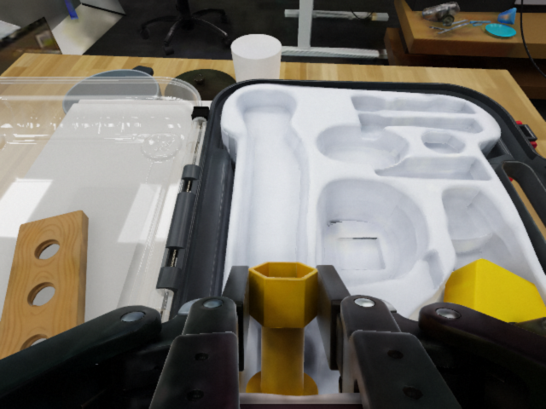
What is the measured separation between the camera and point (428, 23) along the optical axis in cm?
146.0

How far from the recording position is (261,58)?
1.409 ft

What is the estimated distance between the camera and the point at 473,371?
7.7cm

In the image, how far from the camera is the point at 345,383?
70mm

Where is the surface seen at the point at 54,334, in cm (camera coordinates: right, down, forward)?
(-11.5, 6.8, 16.4)

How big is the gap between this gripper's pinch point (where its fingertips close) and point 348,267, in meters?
0.084

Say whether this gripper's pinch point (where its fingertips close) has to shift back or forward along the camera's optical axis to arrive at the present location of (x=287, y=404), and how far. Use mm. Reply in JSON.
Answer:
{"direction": "back", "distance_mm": 77}

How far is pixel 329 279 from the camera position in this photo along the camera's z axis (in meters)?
0.108

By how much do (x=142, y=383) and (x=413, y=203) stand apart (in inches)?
6.44

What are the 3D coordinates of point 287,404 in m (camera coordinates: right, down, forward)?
(0.002, 0.032, 0.049)

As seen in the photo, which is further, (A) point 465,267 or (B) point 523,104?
(B) point 523,104

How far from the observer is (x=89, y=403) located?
0.226 feet

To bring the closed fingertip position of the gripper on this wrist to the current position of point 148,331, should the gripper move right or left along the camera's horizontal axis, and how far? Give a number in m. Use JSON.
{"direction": "left", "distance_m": 0.033}

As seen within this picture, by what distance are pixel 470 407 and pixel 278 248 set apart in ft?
0.371

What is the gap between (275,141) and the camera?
9.09 inches

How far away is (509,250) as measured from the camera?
17.4 centimetres

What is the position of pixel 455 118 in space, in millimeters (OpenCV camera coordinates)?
(137, -65, 233)

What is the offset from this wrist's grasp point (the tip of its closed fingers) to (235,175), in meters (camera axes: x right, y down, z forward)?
(-0.027, -0.052, 0.062)

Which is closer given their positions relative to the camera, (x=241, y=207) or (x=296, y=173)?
(x=241, y=207)

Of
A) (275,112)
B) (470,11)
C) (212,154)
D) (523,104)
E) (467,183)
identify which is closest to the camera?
(467,183)

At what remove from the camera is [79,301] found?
17.7cm

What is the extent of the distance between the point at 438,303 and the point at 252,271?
0.063m

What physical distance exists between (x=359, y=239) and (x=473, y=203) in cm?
7.3

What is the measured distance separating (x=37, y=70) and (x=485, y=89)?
78.6cm

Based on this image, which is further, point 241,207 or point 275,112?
point 275,112

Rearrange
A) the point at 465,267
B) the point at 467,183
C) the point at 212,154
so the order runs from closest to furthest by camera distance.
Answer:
1. the point at 465,267
2. the point at 467,183
3. the point at 212,154
